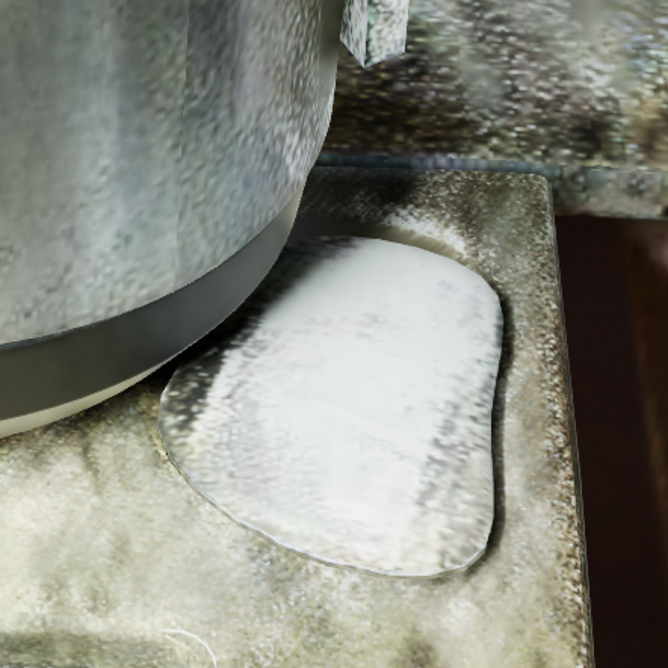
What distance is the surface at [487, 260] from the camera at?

approximately 31.3 inches

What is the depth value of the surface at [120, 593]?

approximately 27.2 inches

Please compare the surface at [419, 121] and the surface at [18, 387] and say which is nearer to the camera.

the surface at [18, 387]

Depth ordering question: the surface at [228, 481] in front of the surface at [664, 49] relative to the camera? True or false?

true

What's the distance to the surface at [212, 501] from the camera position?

approximately 28.0 inches

